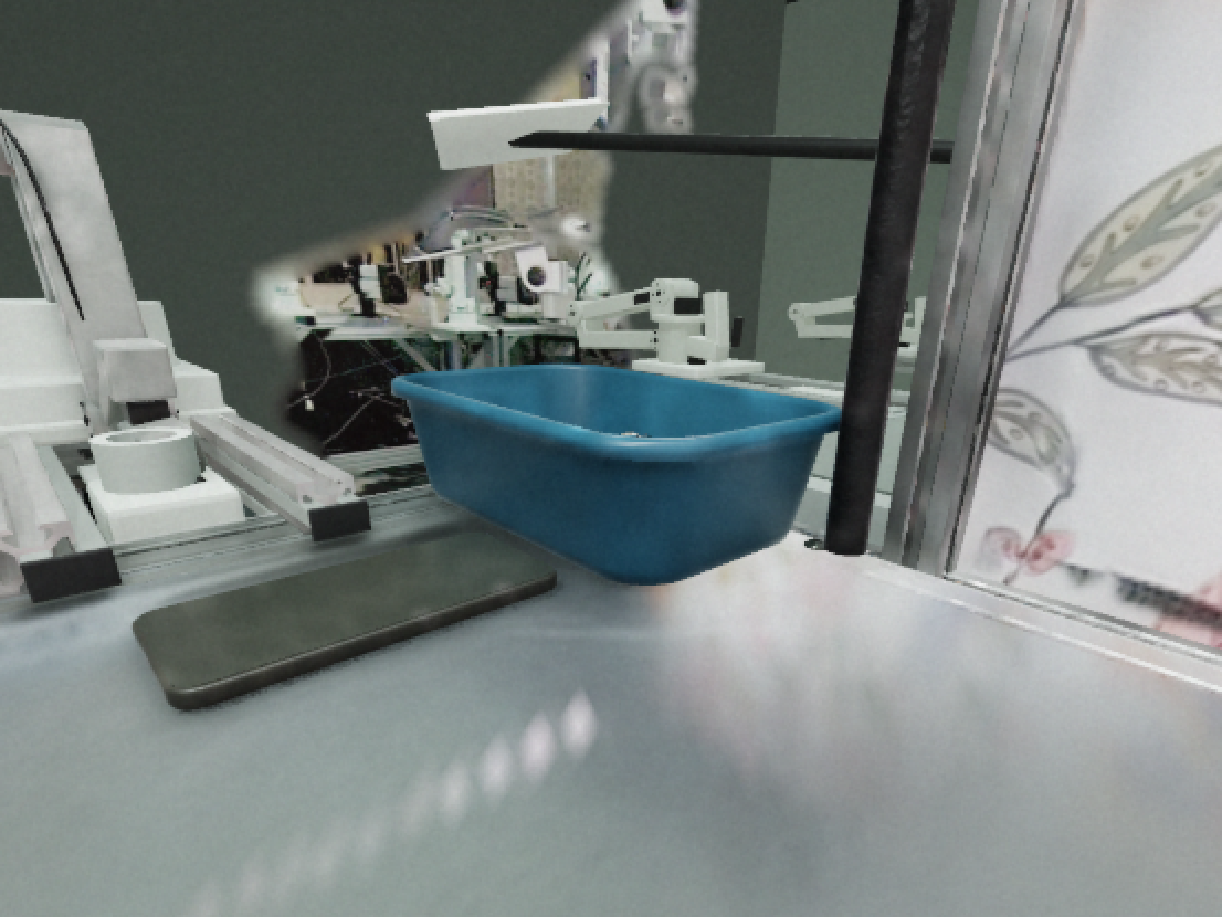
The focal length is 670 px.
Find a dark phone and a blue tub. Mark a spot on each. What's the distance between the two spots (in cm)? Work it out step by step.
Dark phone: at (443, 580), depth ≈ 28.8 cm
Blue tub: at (566, 471), depth ≈ 29.6 cm
Offset across the image ≈ 7.1 cm
Depth offset = 29.6 - 28.8 = 0.8 cm
Distance = sqrt(offset across the image^2 + depth offset^2) = sqrt(7.1^2 + 0.8^2) = 7.1 cm
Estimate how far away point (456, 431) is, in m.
0.36
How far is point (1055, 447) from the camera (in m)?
0.31
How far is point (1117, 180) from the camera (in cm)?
27.2
